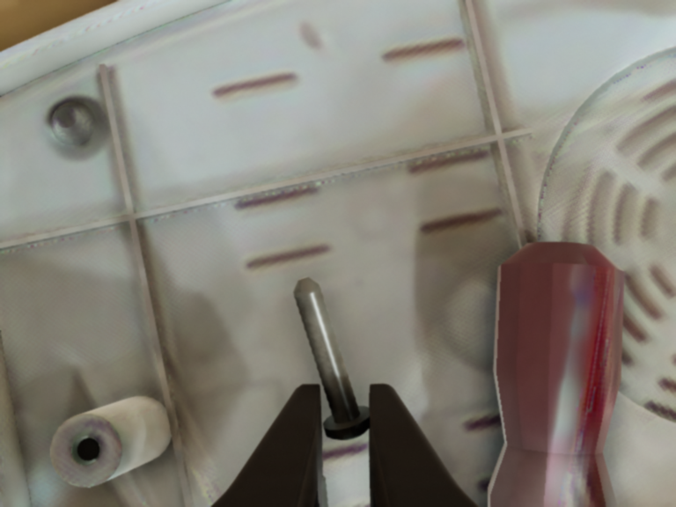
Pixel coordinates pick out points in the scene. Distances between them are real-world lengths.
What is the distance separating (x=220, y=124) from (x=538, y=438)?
0.080 meters

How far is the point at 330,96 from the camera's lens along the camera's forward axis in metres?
0.154

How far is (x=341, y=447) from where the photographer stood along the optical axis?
0.481 feet

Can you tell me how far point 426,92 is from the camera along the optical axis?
154 millimetres

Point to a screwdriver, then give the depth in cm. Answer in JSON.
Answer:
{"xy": [561, 331], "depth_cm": 12.9}

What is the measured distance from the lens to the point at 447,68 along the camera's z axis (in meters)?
0.155

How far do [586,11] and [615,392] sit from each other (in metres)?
0.073

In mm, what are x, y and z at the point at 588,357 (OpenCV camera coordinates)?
(39, 16, 128)

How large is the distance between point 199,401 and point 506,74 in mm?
84

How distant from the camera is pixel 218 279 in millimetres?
150

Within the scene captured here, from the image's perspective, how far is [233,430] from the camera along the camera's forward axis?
0.147 meters

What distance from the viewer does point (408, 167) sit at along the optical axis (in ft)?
0.501

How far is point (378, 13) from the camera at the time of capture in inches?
6.15

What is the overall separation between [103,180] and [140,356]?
0.111 ft

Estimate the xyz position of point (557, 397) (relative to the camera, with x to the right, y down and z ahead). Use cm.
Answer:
(3.5, 2.3, 12.8)
